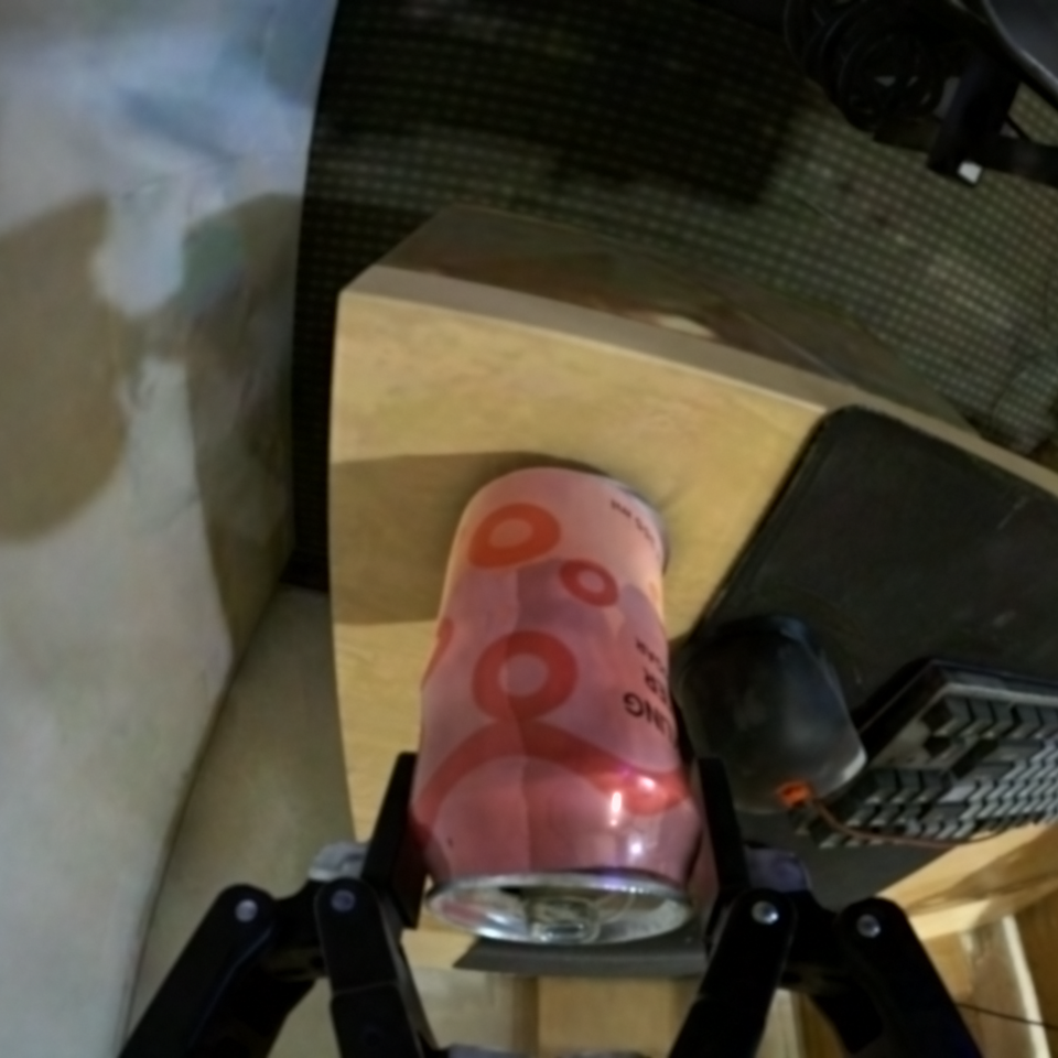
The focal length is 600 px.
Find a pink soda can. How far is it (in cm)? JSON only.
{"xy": [615, 842], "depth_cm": 9.3}
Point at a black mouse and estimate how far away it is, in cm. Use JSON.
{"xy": [729, 705], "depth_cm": 20.9}
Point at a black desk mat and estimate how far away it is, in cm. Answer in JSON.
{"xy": [873, 542], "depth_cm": 19.7}
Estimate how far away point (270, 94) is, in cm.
52.8
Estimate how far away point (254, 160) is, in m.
0.563
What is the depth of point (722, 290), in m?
0.253
